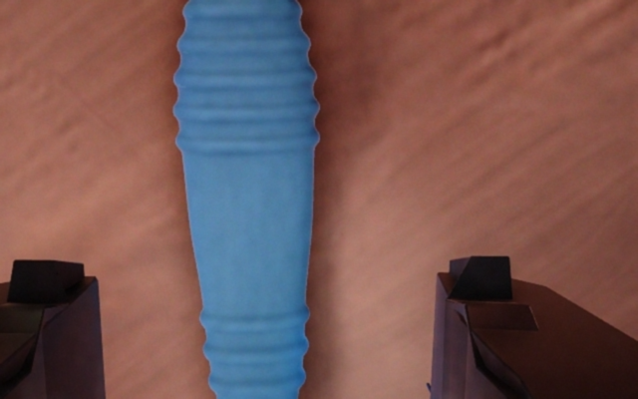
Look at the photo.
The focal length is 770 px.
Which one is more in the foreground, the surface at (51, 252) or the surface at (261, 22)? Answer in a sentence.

It looks like the surface at (261, 22) is nearer.

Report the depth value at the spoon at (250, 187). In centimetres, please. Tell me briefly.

Depth: 13 cm.

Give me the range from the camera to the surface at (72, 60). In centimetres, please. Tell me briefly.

13 cm or so.

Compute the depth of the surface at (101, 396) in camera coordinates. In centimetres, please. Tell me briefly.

Approximately 9 cm.

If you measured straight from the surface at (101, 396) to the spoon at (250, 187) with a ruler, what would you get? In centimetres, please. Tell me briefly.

Roughly 5 cm in a straight line.

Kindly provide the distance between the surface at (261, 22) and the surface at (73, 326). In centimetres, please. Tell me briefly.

~6 cm

